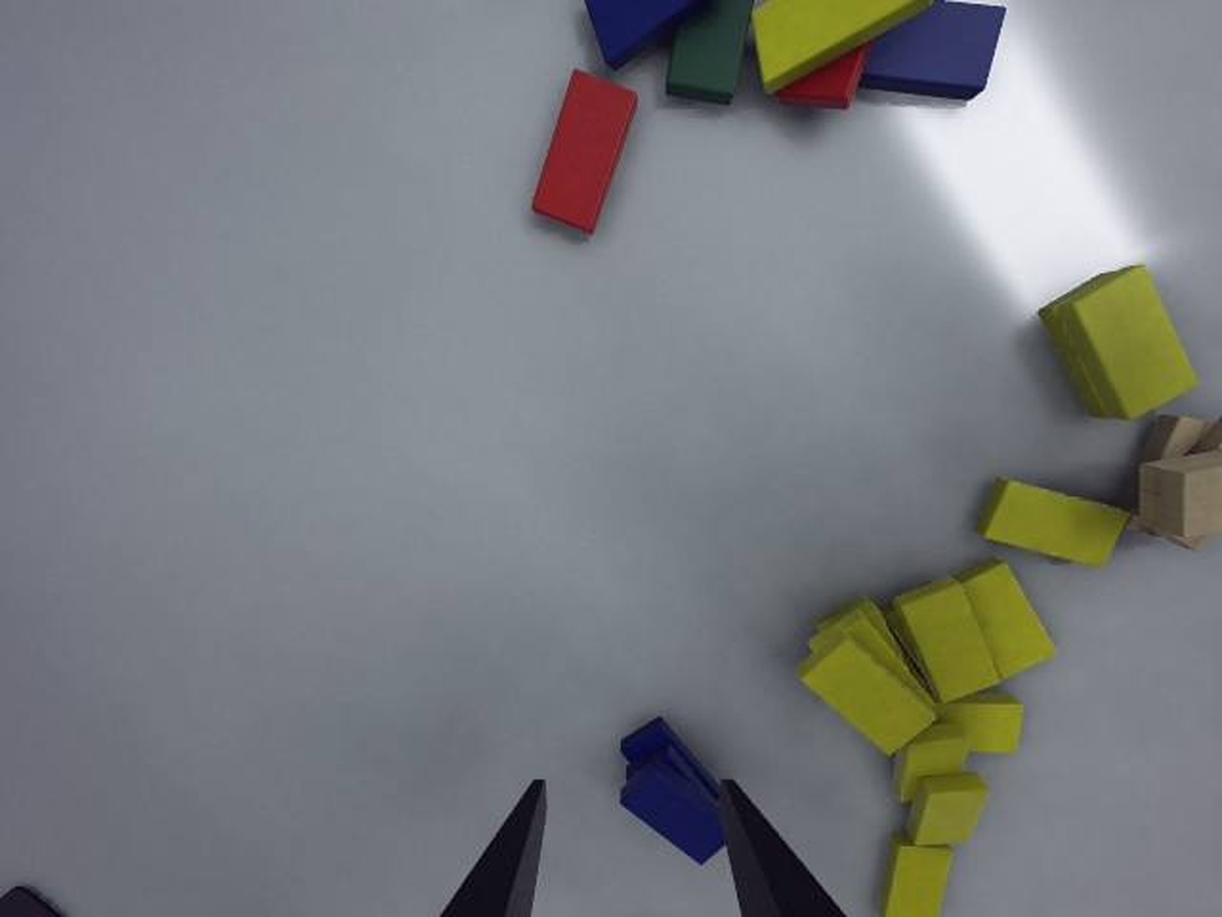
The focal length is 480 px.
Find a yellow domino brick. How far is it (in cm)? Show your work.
Position in the image: (940, 637)
Edges: (924, 586), (967, 693)
Apparent size = √((967 − 924)² + (693 − 586)²) = 115 px
True size ≈ 4.2 cm
Depth = focal length × true size / apparent size = 480 × 4.2 / 115 = 17.5 cm
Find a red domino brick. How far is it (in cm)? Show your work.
Position in the image: (583, 115)
Edges: (551, 141), (618, 164)
Apparent size = √((618 − 551)² + (164 − 141)²) = 71 px
True size ≈ 2.2 cm
Depth = focal length × true size / apparent size = 480 × 2.2 / 71 = 14.9 cm
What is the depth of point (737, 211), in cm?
15.8
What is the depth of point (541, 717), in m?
0.204
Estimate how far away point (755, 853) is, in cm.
8.5
